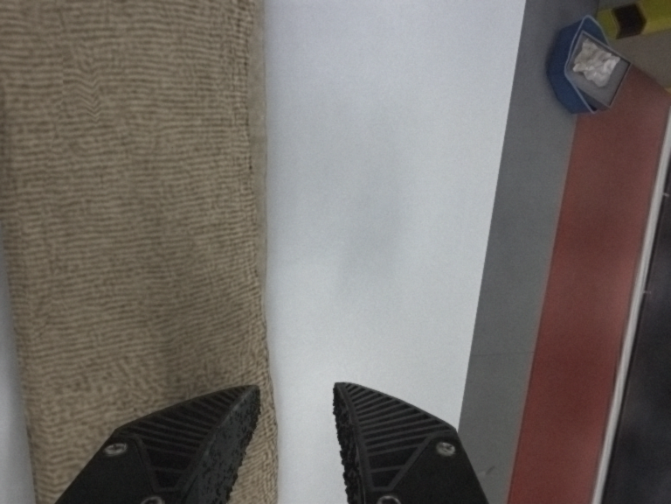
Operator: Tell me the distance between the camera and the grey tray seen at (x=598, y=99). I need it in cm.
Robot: 162
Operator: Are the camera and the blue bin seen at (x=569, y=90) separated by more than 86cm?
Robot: Yes
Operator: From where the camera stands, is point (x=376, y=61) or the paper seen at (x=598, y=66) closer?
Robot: point (x=376, y=61)
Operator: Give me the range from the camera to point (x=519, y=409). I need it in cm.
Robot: 183
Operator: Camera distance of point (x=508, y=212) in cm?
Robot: 159
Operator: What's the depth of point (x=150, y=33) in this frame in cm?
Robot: 14
